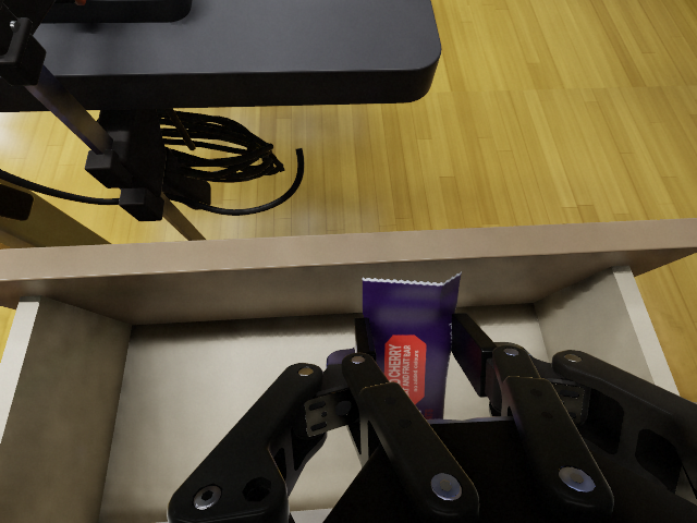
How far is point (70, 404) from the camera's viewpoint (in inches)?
8.60

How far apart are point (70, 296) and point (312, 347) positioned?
0.552 ft

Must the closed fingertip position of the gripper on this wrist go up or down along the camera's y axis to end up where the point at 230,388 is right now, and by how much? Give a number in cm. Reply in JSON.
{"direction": "down", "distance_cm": 6.7}

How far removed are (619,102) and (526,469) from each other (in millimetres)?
1754

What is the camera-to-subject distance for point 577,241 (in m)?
0.192

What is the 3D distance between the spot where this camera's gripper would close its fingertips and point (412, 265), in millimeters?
42

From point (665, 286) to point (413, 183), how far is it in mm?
850

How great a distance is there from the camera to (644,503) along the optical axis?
6.7 cm

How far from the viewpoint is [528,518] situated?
0.212 ft

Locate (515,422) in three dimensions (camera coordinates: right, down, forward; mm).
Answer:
(43, 42, 87)

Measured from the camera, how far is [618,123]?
1.290m

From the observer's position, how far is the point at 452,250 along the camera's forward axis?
0.619 feet

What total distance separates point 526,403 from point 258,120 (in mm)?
1350

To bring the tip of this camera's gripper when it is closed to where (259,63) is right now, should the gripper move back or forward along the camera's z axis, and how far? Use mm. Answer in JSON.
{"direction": "forward", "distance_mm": 25}

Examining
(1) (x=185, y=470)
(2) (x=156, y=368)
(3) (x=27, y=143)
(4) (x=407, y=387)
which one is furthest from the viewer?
(3) (x=27, y=143)

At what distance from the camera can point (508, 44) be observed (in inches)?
56.55

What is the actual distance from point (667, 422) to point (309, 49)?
8.86 inches

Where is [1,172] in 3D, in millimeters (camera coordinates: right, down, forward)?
(-226, -58, 220)

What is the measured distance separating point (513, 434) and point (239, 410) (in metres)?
0.234

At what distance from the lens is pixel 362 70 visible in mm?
193

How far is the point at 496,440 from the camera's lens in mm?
84

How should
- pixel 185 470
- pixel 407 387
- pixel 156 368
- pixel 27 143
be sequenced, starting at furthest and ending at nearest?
pixel 27 143, pixel 156 368, pixel 185 470, pixel 407 387

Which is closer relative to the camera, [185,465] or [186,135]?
[185,465]

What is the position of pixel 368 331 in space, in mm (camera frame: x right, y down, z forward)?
(9, 30, 145)

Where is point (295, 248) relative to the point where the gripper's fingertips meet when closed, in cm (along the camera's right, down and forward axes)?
(-5.9, -4.2, 2.0)

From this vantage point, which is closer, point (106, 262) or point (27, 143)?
point (106, 262)

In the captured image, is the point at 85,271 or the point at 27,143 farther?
the point at 27,143
